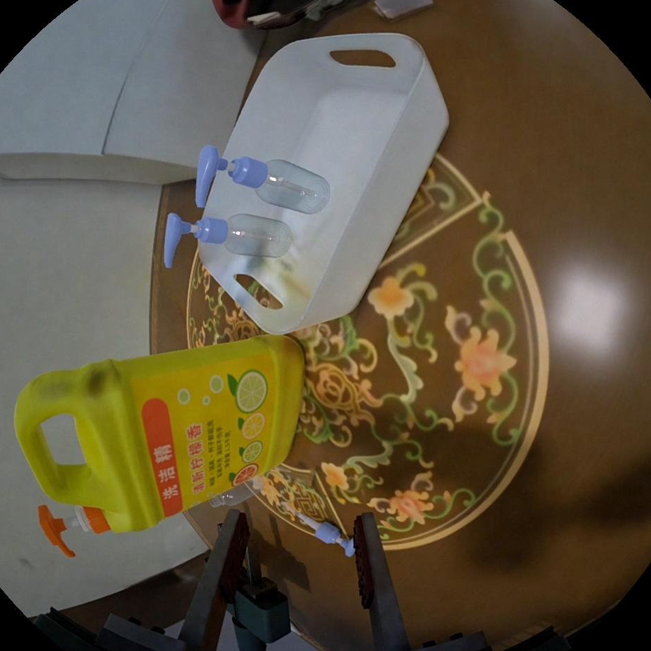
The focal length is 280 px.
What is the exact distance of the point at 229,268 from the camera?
8.95 inches

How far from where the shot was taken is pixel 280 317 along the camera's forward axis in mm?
192

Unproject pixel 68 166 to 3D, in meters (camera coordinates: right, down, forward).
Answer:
(-0.338, -0.215, 0.217)

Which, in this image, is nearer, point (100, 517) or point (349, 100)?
point (100, 517)

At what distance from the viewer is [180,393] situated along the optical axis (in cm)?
15.1

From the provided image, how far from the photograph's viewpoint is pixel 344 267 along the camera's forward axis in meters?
0.15

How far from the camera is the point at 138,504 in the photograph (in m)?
0.13

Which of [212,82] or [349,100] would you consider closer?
[349,100]

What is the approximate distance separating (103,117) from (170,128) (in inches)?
3.28

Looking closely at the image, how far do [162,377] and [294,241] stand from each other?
0.16 metres

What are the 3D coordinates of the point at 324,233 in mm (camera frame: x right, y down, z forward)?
(0, -75, 219)

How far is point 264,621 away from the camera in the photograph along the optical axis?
0.638 ft

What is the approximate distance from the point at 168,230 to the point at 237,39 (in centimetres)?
32.0

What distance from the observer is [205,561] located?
284 millimetres

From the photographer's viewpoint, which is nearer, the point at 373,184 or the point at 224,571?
the point at 224,571

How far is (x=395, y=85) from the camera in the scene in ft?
0.49

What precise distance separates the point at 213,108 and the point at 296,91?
148 millimetres
